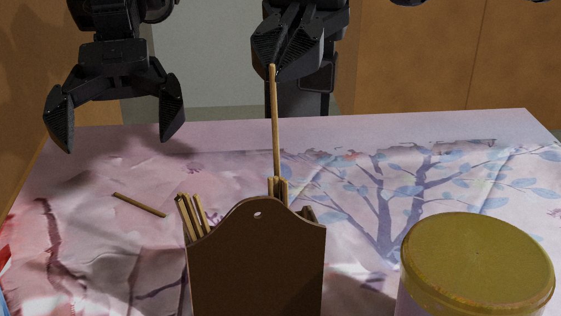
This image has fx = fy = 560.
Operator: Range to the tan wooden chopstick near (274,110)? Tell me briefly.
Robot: Approximately 19.1 inches.
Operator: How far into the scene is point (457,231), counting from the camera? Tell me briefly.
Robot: Approximately 20.5 inches.
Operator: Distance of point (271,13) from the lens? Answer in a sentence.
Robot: It's 21.5 inches away.
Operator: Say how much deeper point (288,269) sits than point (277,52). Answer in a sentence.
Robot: Point (288,269) is farther by 3.3 inches.
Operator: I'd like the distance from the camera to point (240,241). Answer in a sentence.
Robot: I'd estimate 21.2 inches.
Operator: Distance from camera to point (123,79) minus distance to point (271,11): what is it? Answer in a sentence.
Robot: I'd say 4.7 inches.
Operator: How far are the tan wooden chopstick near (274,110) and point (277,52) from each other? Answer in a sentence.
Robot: That's roughly 2.0 inches.
